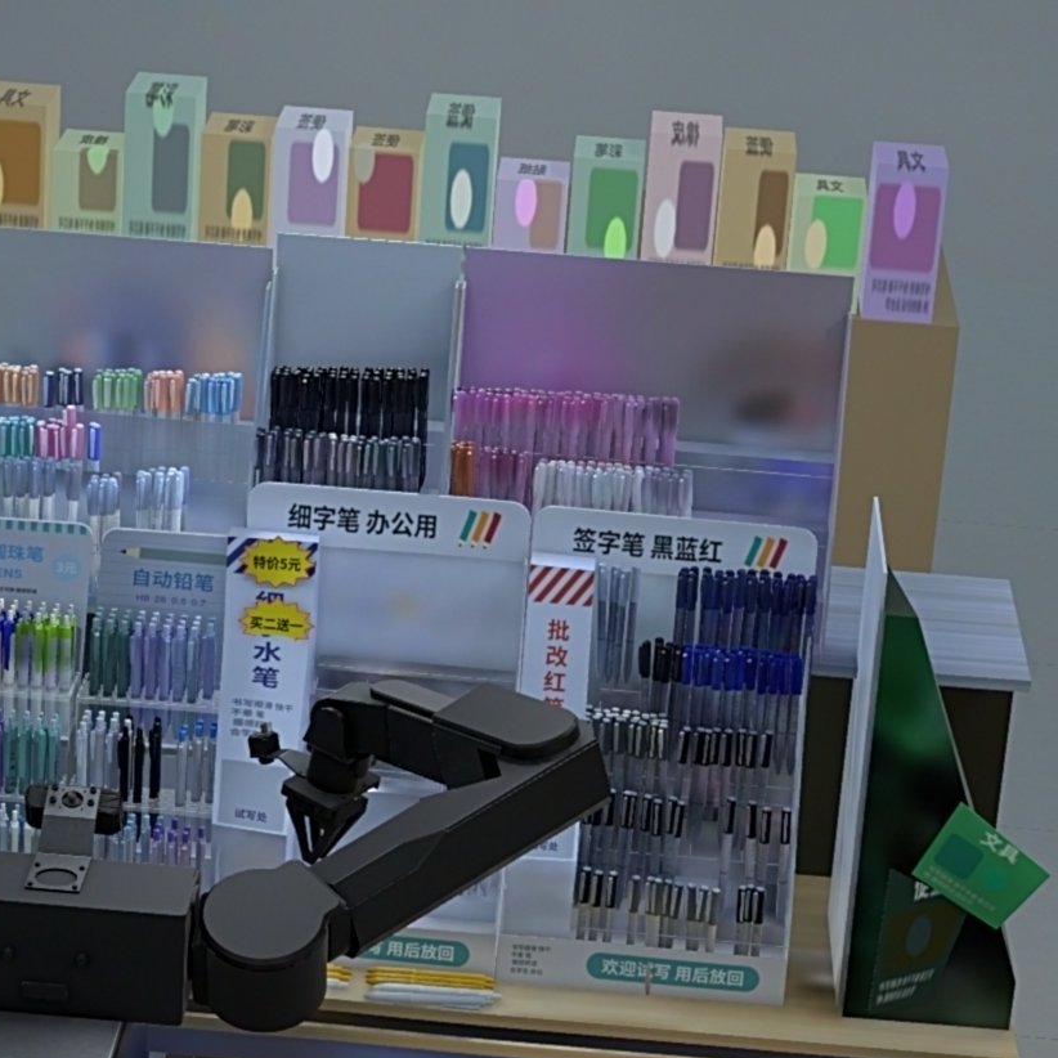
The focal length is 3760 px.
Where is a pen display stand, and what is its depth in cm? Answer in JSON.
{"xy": [695, 882], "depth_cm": 423.7}
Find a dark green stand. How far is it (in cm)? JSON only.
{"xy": [911, 964], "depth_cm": 414.2}
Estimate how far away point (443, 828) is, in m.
3.613
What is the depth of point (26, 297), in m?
4.340
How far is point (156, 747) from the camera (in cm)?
420.5
